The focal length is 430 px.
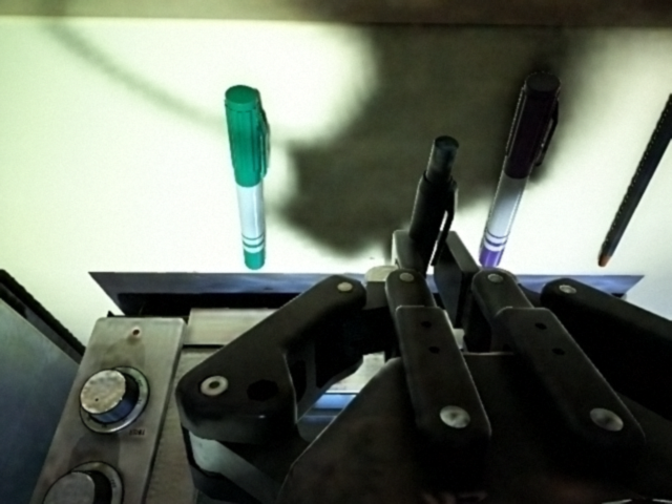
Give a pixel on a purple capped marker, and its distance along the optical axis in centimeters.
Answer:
[534,104], 19.1 centimeters

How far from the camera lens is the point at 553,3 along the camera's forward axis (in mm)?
189

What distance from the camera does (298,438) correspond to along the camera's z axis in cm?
8.3

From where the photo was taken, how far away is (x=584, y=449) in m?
0.070

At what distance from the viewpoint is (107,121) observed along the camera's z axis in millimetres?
216

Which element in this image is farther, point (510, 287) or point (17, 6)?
point (17, 6)

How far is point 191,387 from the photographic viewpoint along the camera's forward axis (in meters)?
0.083

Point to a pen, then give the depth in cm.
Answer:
(431, 186), 13.3 cm

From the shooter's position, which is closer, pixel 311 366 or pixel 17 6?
pixel 311 366

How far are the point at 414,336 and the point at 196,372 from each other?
4.6 centimetres

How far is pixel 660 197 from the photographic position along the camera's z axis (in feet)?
0.861

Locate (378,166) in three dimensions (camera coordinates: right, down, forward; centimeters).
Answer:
(2.4, -4.8, 24.1)

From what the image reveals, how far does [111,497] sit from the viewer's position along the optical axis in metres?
0.253

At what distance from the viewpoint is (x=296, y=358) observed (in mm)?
101

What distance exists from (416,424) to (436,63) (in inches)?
6.52

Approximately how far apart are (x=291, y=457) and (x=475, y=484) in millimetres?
32

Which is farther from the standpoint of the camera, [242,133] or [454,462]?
[242,133]

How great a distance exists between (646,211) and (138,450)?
35.6cm

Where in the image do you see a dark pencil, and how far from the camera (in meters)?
(641,185), 0.243 meters

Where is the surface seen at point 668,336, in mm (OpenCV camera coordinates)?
(77, 20, 100)

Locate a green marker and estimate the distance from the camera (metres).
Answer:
(238, 110), 0.194 metres
